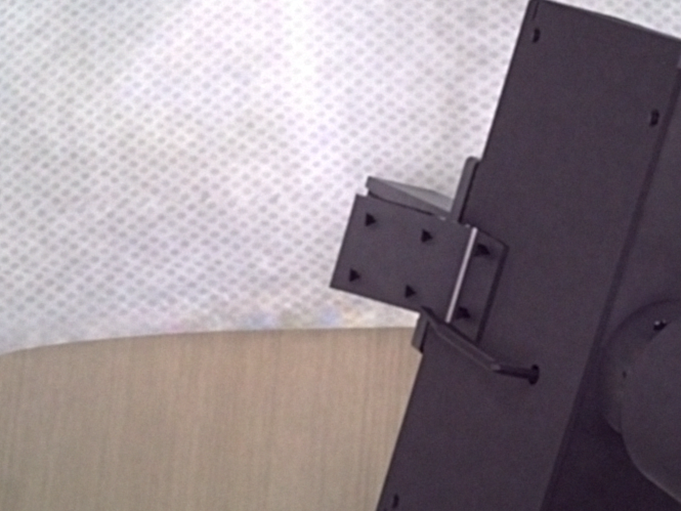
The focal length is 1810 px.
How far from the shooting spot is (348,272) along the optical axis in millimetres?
496

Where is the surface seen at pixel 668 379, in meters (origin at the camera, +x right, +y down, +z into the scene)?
(0.073, 0.028, 0.402)

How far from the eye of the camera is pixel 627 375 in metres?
0.424

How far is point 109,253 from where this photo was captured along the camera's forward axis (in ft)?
1.986

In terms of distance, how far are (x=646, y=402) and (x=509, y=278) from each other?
3.09 inches

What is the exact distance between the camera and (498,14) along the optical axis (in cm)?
61.0

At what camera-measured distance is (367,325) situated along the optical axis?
607 mm

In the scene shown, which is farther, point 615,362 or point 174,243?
point 174,243

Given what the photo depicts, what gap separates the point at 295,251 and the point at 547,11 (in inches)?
5.94

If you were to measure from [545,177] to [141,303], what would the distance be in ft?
0.607

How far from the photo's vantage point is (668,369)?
404mm

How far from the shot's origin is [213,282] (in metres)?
0.603

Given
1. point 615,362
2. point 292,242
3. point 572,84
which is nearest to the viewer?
point 615,362

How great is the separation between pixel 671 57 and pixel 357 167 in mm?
192

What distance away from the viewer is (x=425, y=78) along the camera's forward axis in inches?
23.85

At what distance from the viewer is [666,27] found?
0.617m

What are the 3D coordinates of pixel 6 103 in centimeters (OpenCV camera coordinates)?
(-11.4, -5.2, 62.0)

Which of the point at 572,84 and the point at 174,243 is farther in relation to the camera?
the point at 174,243

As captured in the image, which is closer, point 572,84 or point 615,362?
point 615,362

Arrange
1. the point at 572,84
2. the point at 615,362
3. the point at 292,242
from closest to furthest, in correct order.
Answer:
the point at 615,362
the point at 572,84
the point at 292,242

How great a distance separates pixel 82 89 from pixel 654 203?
24.9 centimetres

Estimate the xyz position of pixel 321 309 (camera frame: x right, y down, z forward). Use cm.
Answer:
(-0.6, 1.8, 60.4)

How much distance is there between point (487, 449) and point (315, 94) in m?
0.175
